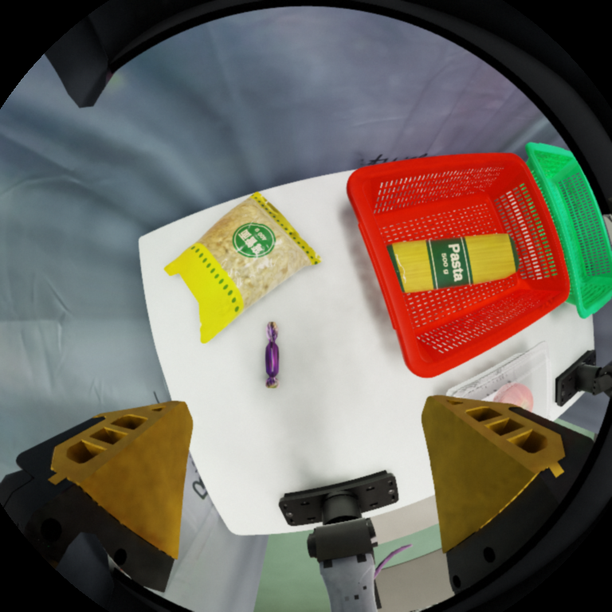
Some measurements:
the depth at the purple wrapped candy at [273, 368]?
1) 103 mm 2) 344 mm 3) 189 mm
2
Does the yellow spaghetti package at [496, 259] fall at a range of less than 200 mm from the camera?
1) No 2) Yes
1
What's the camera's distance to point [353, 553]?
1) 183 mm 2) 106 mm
1
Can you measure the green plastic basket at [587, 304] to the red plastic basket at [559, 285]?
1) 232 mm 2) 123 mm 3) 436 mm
2
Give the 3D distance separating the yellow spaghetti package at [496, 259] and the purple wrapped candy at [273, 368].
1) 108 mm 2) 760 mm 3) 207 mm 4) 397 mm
4
